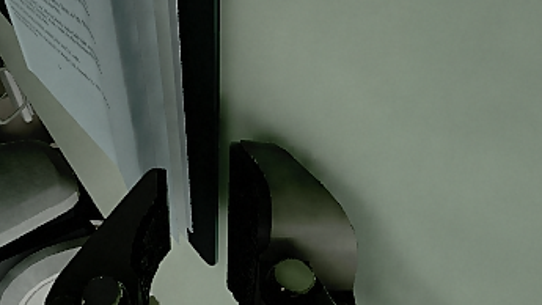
Q: How far apart are point (247, 148) and point (87, 293) in real space, point to point (mm)?
A: Roughly 46 mm.
Q: I'd like the distance from the camera to point (82, 241). I need it in mm.
A: Roughly 496 mm.
Q: Camera-to-point (247, 148) range (mm)?
A: Roughly 98 mm.
Q: depth of point (241, 299)
I need it in mm.
A: Roughly 127 mm.
Q: How far is point (2, 176) from where the picture was taken (mm)?
A: Roughly 455 mm.
Q: Given point (65, 222) and point (58, 79), return the one closer to the camera.
A: Point (58, 79).
Q: Please verify whether the lens is less than 44 mm from point (87, 293). Reply YES or NO.
A: NO.
Q: What distance separates point (241, 299) from point (82, 241) (mm)?
A: Roughly 439 mm.
